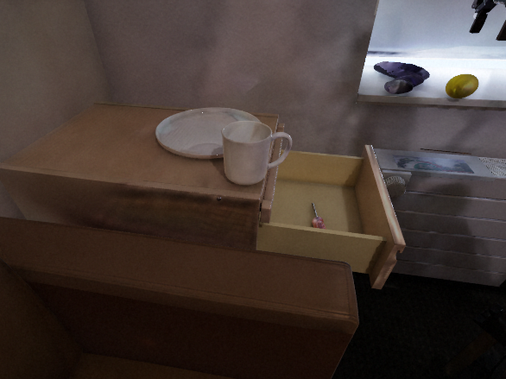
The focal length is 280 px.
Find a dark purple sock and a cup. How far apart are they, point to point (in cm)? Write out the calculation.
Dark purple sock: at (404, 78), depth ≈ 85.2 cm
Cup: at (241, 140), depth ≈ 56.4 cm
Difference across the image ≈ 55.2 cm
Depth difference = 85.2 - 56.4 = 28.8 cm
Total distance = √(difference across the image² + depth difference²) = √(55.2² + 28.8²) = 62.3 cm
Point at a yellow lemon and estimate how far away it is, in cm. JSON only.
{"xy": [470, 83], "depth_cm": 72.6}
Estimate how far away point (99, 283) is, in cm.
43.8
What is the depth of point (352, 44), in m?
0.756
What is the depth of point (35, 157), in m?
0.628
